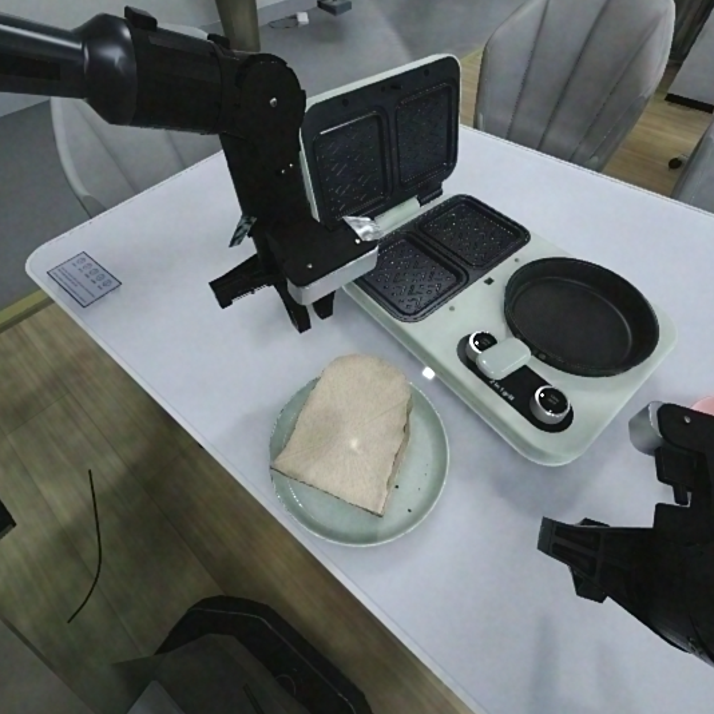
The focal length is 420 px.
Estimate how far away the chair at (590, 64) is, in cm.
113.2
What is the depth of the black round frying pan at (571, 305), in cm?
46.5
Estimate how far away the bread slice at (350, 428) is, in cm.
39.4
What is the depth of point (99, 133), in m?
0.822
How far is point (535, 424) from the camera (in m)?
0.398
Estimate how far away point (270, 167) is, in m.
0.304
